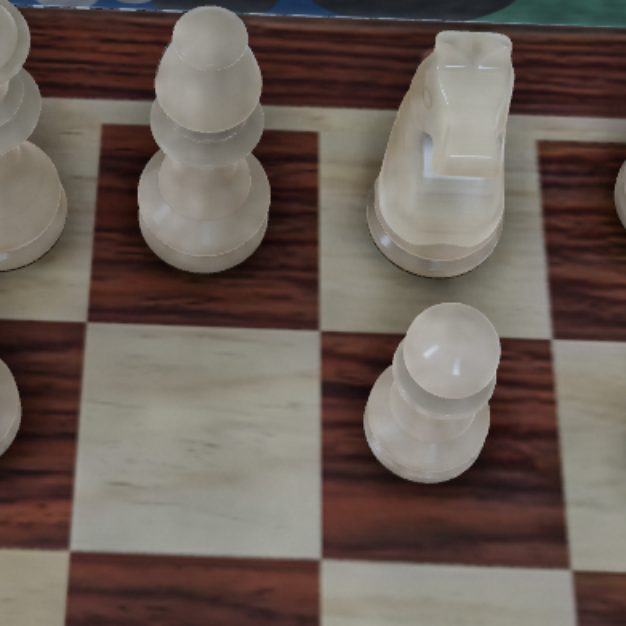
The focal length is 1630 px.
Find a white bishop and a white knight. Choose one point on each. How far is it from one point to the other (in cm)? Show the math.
White bishop: pixel (197, 181), depth ≈ 20.4 cm
White knight: pixel (426, 210), depth ≈ 20.5 cm
Gap across the image ≈ 2.9 cm
Depth gap = 20.5 − 20.4 = 0.1 cm
Distance = √(gap across the image² + depth gap²) = √(2.9² + 0.1²) = 2.9 cm
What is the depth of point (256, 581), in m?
0.196
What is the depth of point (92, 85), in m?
0.231
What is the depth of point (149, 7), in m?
0.272
